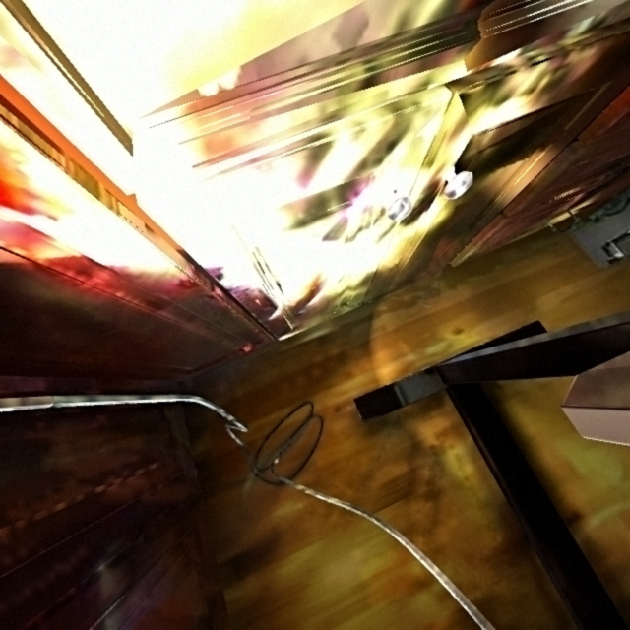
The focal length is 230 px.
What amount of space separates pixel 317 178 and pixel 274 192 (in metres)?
0.043

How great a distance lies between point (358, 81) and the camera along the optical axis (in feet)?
0.513

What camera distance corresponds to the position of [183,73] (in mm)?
122

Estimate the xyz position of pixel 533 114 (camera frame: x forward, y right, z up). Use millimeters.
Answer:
(267, 255, 235)

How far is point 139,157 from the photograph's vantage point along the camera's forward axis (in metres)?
0.146

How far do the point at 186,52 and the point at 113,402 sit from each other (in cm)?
26.0

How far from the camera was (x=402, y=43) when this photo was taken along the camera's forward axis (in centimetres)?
15.5

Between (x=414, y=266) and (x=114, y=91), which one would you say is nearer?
(x=114, y=91)

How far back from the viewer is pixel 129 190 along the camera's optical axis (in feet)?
0.526

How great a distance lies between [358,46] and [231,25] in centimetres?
7.8

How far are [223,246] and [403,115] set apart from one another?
20.4 centimetres

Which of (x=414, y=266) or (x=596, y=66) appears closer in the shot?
(x=596, y=66)

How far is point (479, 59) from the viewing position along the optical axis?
176 millimetres

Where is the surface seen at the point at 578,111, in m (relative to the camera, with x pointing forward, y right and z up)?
(0.287, 0.332, 0.256)

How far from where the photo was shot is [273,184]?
0.202m

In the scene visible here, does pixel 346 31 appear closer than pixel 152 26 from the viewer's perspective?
No

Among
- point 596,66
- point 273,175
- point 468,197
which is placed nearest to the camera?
point 273,175

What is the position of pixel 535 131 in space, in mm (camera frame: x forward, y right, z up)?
(285, 274, 229)

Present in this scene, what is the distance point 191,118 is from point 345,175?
13.5 centimetres

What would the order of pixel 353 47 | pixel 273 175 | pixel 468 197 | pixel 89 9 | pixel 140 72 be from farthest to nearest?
pixel 468 197 → pixel 273 175 → pixel 353 47 → pixel 140 72 → pixel 89 9

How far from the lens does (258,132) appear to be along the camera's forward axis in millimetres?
160

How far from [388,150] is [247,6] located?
149 millimetres

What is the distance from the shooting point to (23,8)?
9.2 centimetres
